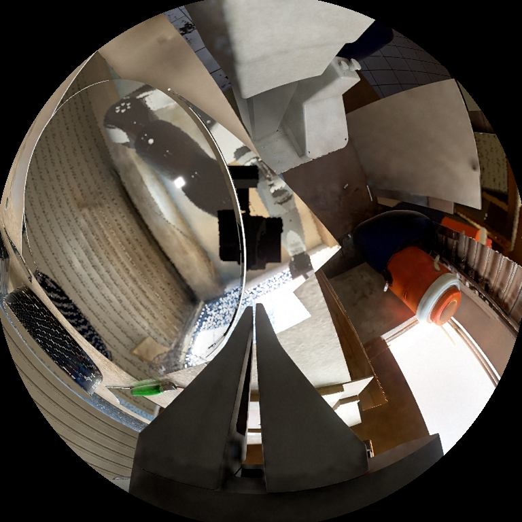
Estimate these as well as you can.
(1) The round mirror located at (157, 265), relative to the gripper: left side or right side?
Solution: Left
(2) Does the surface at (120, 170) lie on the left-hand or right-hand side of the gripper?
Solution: Left
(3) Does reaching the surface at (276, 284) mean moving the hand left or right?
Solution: Right
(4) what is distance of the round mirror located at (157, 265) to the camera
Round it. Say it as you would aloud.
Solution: Twelve centimetres
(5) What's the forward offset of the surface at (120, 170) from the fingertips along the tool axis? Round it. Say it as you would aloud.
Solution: Four centimetres
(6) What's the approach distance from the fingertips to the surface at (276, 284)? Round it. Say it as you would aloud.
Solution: Three centimetres
